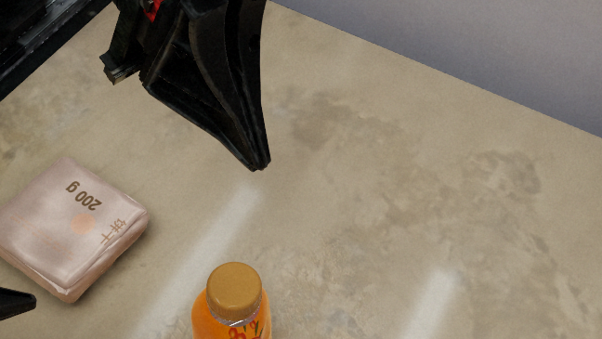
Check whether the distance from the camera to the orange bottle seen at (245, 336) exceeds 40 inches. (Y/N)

N

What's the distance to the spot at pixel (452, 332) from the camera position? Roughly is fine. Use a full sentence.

From where the picture was taken, the spot at pixel (452, 332) is about 24 inches away.

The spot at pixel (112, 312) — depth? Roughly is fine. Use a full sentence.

The distance between the lens and the spot at pixel (112, 312) is 24 inches.

